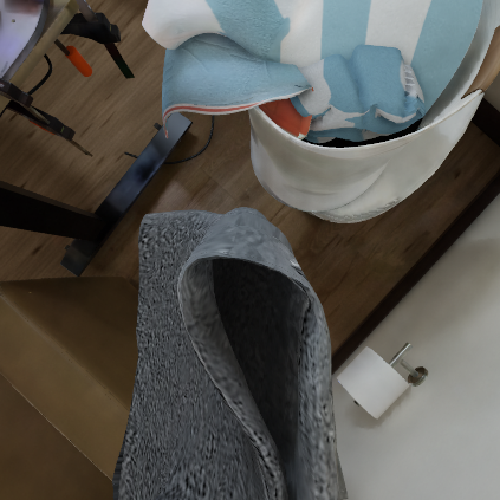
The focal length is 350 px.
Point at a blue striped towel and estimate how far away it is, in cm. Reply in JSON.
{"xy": [235, 8], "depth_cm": 45.2}
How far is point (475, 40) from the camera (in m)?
0.553
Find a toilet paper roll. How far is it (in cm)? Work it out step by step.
Location: (359, 382)
Opposite edges: (355, 399), (389, 365)
Span in the image = sqrt((389 - 355)^2 + (399 - 365)^2) = 48 px
Real span: about 10.2 cm
Distance = focal length * real span / span in the image = 350 * 10.2 / 48 = 74.4 cm
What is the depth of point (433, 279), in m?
1.089
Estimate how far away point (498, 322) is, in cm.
70.8
